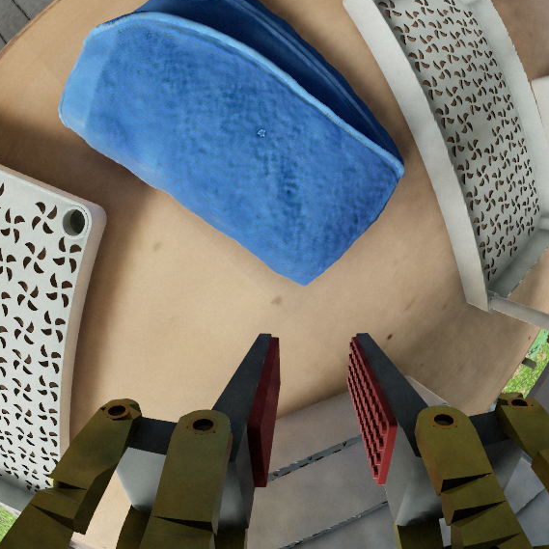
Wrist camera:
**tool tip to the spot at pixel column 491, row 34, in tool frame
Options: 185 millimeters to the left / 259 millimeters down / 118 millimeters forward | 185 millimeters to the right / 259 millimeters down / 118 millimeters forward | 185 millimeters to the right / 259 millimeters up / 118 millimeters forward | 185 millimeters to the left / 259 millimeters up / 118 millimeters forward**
185 millimeters to the right / 259 millimeters up / 118 millimeters forward

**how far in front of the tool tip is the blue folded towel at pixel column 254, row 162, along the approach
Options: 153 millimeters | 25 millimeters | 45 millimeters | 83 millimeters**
25 millimeters

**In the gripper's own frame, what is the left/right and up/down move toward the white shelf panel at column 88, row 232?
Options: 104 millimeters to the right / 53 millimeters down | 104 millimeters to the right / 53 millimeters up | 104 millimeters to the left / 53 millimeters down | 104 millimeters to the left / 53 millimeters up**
104 millimeters to the left / 53 millimeters up

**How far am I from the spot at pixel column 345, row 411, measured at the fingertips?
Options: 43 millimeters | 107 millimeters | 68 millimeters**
107 millimeters

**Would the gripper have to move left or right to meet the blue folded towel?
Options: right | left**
left

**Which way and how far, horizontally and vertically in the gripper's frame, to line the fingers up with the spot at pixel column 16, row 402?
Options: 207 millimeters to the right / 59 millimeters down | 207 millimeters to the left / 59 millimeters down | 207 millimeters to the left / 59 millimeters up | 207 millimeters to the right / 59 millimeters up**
207 millimeters to the left / 59 millimeters down

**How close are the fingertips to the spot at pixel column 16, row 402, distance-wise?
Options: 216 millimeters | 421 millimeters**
216 millimeters

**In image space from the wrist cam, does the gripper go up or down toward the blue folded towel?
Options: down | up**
up

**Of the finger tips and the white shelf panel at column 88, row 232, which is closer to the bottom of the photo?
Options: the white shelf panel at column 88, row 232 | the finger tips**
the finger tips

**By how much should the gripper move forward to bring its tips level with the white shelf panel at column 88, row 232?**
10 millimeters.

